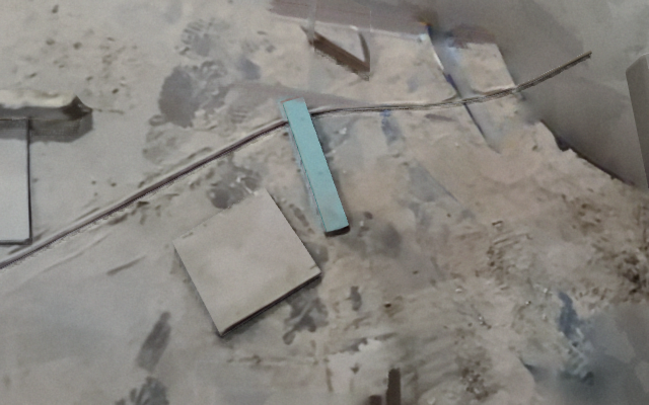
3D dist the spot at (174, 246) to the turquoise strip near (320, 190): 0.26 m
the turquoise strip near (320, 190) depth value: 1.02 m
depth reading for the spot at (300, 100): 1.08 m
camera depth of the spot at (311, 181): 1.03 m
the spot at (326, 216) distance to camera: 1.01 m
camera-to-spot at (174, 246) distance: 0.99 m
the spot at (271, 286) z-depth: 0.97 m
the spot at (314, 144) observed depth: 1.05 m
